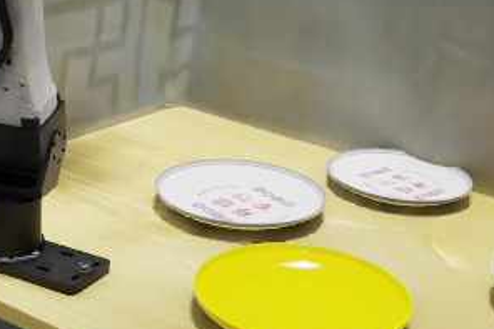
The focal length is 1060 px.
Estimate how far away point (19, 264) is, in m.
1.001
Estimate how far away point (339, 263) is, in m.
1.049
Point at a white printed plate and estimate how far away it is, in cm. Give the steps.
Position in the image: (438, 186)
Endpoints: (327, 165), (472, 189)
Size in the image = sqrt((472 - 327)**2 + (189 - 165)**2) = 147 px
Real size ~ 17.8 cm
Depth = focal length * real size / size in the image = 1060 * 17.8 / 147 = 128.4 cm
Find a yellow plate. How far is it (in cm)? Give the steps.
Position in the image: (262, 276)
Endpoints: (193, 287), (412, 311)
Size in the image = sqrt((412 - 193)**2 + (311 - 287)**2) = 220 px
Real size ~ 20.0 cm
Depth = focal length * real size / size in the image = 1060 * 20.0 / 220 = 96.4 cm
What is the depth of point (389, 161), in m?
1.375
